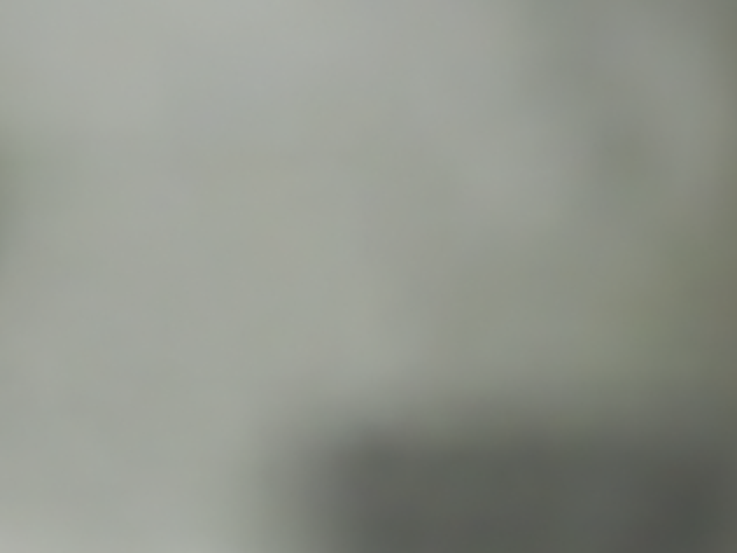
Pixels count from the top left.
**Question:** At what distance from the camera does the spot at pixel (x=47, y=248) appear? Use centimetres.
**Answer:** around 6.9 cm

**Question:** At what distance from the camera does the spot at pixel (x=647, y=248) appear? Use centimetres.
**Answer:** around 7.1 cm

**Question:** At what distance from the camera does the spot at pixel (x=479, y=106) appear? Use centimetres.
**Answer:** around 6.7 cm

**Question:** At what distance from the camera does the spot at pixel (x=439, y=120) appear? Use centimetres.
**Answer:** around 6.7 cm

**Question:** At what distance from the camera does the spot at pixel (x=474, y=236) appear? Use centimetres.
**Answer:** around 7.0 cm

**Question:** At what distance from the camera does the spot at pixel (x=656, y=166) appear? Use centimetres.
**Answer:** around 6.9 cm

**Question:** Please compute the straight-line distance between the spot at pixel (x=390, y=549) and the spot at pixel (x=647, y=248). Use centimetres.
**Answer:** around 2.3 cm

